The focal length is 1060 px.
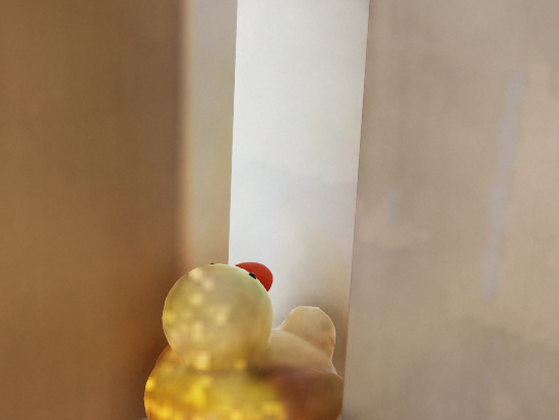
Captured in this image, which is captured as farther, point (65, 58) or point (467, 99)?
point (65, 58)

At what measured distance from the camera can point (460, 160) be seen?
355mm

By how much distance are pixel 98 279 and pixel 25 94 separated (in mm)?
83

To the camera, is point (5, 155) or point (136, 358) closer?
point (5, 155)

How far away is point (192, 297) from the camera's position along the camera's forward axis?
402 mm

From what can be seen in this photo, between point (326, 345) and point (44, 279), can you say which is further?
point (326, 345)

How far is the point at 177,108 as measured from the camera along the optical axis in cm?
43.2

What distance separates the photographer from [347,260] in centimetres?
46.3

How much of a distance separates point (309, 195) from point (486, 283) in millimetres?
133

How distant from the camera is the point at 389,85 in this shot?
0.37 meters

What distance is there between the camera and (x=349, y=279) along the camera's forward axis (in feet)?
1.52

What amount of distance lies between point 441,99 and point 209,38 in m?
0.12

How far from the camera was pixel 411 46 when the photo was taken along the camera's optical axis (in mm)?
361

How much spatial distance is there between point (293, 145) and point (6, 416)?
170mm

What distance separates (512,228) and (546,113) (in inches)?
1.56

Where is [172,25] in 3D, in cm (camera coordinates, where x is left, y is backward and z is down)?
(4.3, -42.1, -7.3)

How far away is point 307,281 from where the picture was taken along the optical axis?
481 millimetres

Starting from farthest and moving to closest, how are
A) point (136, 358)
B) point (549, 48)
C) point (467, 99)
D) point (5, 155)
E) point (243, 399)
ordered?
point (136, 358) > point (243, 399) > point (5, 155) > point (467, 99) > point (549, 48)

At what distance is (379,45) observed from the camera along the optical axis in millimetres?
370

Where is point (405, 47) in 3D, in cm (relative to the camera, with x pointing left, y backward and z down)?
(-4.3, -36.3, -5.6)

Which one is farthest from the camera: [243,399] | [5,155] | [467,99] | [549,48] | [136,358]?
[136,358]

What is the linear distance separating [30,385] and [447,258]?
0.17 meters

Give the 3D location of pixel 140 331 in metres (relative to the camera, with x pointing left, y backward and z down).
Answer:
(0.058, -0.444, 0.051)
